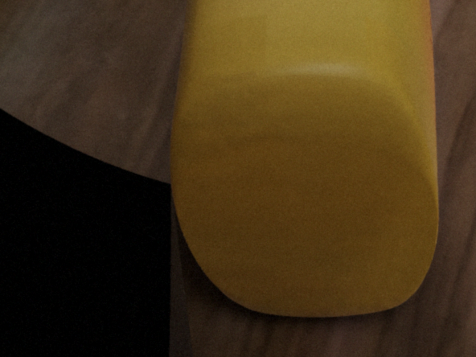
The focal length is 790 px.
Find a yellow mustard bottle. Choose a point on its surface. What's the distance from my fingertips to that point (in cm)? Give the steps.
Where the fingertips would meet: at (304, 289), depth ≈ 12.4 cm
Yellow mustard bottle: at (313, 213), depth ≈ 15.4 cm
Ahead = object depth − fingertip depth = 15.4 − 12.4 = 3.0 cm
Right of the fingertips ≈ 0.1 cm
Down from the fingertips ≈ -1.3 cm
Straight-line distance = √(ahead² + right² + down²) = √(3.0² + 0.1² + (-1.3)²) = 3.3 cm
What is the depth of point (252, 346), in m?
0.200
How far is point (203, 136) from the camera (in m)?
0.134
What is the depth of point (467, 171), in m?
0.233
